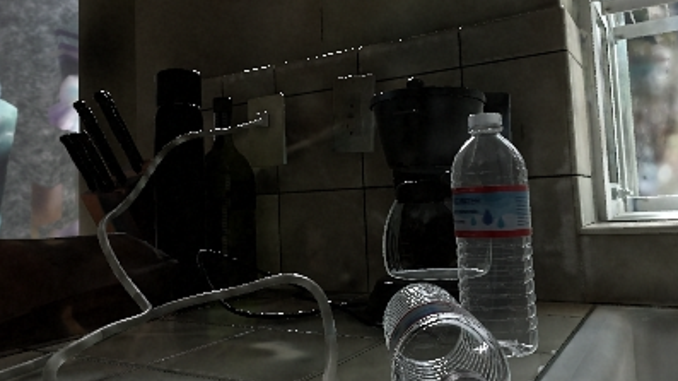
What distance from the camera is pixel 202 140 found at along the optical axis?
0.836 metres

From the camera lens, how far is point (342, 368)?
45.3cm

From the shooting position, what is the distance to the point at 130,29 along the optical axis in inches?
44.95

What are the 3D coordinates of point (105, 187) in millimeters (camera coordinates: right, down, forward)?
(-339, -6, 831)

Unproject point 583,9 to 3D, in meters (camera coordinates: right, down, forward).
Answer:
(0.343, -0.255, 0.775)

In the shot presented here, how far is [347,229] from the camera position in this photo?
0.840m

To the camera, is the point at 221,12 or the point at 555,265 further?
the point at 221,12

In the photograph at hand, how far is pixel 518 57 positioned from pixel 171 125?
0.483 m

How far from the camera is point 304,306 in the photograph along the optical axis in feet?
2.422

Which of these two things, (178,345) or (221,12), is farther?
(221,12)

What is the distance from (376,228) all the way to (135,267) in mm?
324

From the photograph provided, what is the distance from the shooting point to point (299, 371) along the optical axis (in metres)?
0.450

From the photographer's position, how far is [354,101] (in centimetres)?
82.5

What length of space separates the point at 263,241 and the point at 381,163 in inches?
9.68

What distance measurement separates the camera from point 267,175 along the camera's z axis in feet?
3.017

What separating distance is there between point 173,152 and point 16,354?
13.18 inches

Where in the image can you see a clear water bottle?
(484, 293)

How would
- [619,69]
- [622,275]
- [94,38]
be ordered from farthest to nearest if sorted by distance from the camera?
[94,38] → [619,69] → [622,275]
